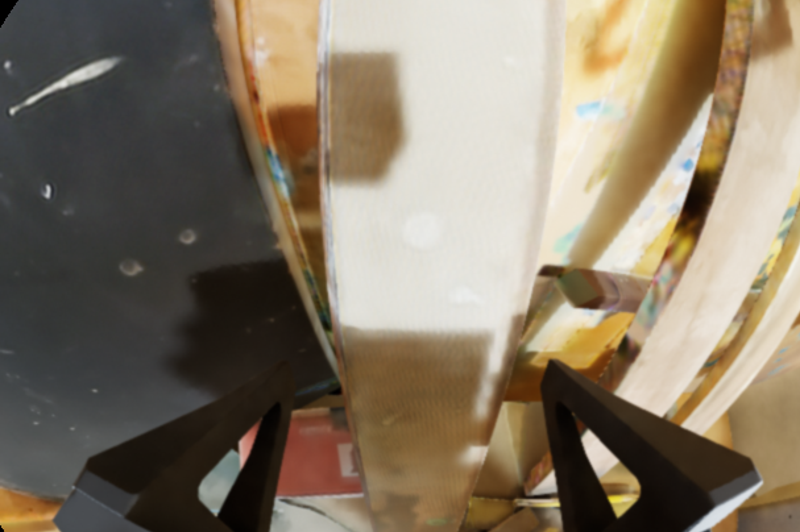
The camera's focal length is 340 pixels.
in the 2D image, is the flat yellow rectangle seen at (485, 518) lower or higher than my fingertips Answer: Lower
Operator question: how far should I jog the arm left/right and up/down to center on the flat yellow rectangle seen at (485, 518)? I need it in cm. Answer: Right 6 centimetres, then down 23 centimetres
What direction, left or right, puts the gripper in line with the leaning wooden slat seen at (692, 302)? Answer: Right
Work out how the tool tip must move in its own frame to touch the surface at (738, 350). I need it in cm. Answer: Right 23 centimetres, then down 4 centimetres, then forward 3 centimetres
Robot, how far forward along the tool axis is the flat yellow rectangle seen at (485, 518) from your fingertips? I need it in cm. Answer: About 4 centimetres
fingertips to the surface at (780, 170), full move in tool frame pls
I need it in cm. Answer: Right 17 centimetres, then up 9 centimetres, then forward 2 centimetres
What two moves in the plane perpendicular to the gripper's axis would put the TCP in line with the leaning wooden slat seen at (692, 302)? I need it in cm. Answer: Right 13 centimetres, then up 1 centimetre
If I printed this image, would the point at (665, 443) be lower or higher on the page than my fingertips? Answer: Lower
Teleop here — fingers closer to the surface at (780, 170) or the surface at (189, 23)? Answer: The surface at (189, 23)
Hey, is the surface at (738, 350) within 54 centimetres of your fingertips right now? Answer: Yes
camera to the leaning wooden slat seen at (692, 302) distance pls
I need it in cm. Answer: About 13 centimetres
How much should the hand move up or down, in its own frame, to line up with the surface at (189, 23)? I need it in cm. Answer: Up 12 centimetres
